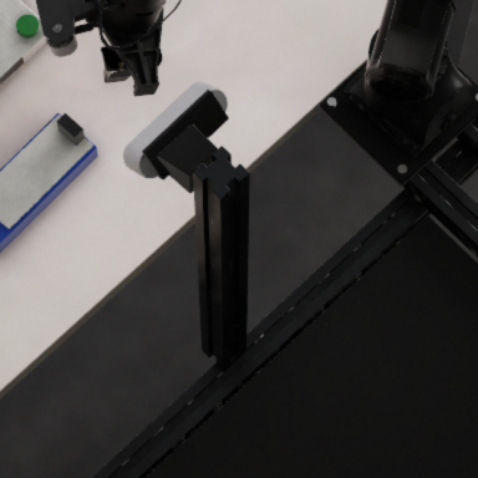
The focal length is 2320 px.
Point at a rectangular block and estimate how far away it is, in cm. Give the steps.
Position in the image: (29, 182)
Opposite edges: (6, 163), (48, 205)
Size in pixels = sqrt((48 - 6)^2 + (205 - 163)^2) = 59 px
Real size: about 5.7 cm
Distance from the camera = focal length * real size / size in pixels = 2320 * 5.7 / 59 = 224.1 cm
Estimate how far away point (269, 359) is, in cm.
218.8
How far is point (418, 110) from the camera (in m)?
2.102
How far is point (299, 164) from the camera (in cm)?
301.4
